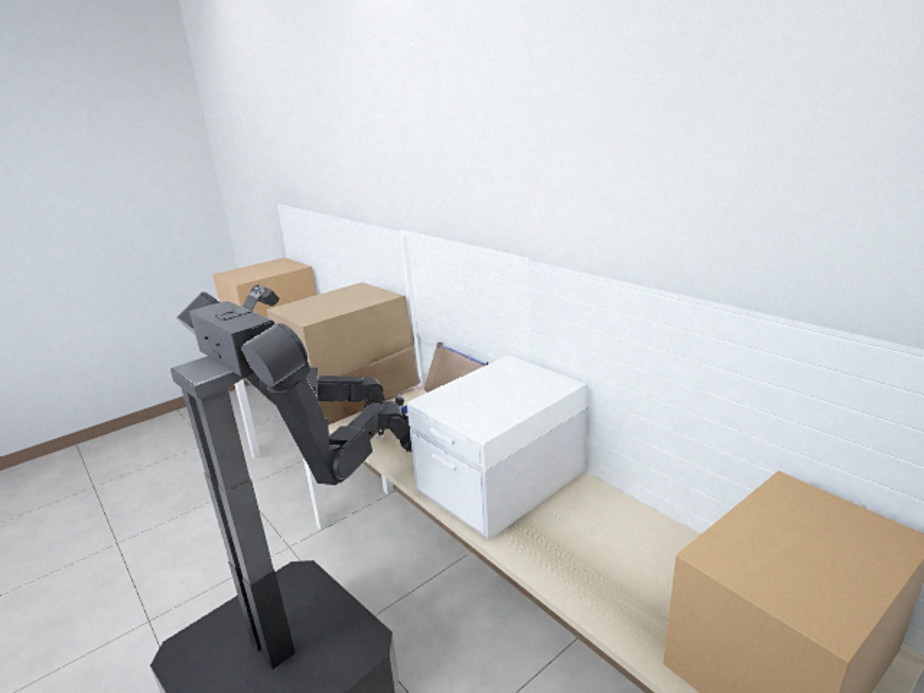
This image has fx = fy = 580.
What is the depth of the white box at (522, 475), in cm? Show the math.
Physical size ~ 53.0 cm
Edges: (416, 487), (584, 469)
Size in pixels = sqrt((584 - 416)**2 + (487 - 469)**2) = 169 px
Distance from the camera = focal length * physical size / size in pixels = 580 * 53.0 / 169 = 181.9 cm
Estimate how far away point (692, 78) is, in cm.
122.5
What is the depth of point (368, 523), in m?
2.78
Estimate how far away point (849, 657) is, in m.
0.89
